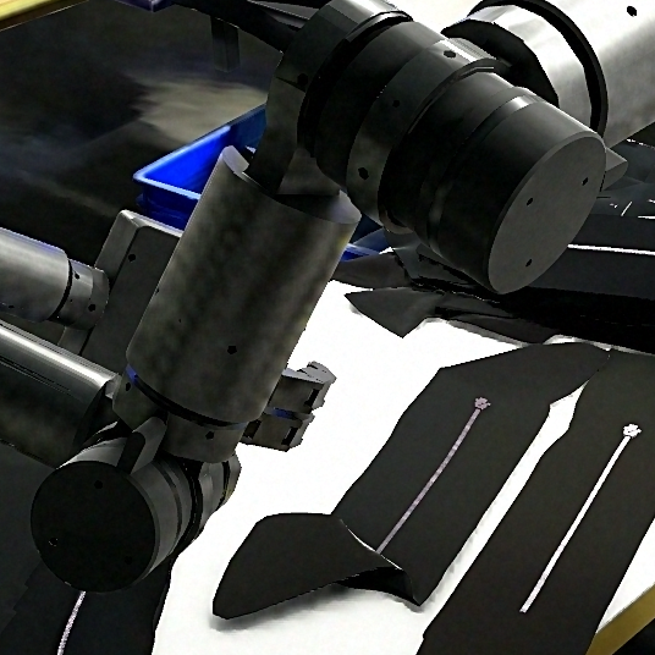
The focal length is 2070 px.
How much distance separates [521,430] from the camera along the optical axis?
1.91 m

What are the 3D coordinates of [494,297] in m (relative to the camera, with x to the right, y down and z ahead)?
(0.169, -0.030, 2.097)

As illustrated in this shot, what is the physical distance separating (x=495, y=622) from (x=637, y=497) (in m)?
0.21

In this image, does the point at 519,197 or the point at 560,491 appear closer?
the point at 519,197

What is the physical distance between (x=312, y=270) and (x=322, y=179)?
5.1 centimetres

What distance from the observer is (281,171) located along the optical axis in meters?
1.06

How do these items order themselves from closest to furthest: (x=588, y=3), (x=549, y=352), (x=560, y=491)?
1. (x=588, y=3)
2. (x=560, y=491)
3. (x=549, y=352)

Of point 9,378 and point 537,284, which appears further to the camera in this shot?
point 537,284

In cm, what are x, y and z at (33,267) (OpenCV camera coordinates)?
(-18.3, -3.8, 129.1)

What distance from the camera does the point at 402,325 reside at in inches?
81.94

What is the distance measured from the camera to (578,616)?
5.482 ft

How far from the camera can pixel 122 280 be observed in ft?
4.37

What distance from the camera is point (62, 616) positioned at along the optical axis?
167.9cm

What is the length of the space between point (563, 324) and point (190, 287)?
1.03m

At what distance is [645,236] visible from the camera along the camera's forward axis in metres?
2.06

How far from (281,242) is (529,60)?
157 millimetres

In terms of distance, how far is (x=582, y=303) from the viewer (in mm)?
2061
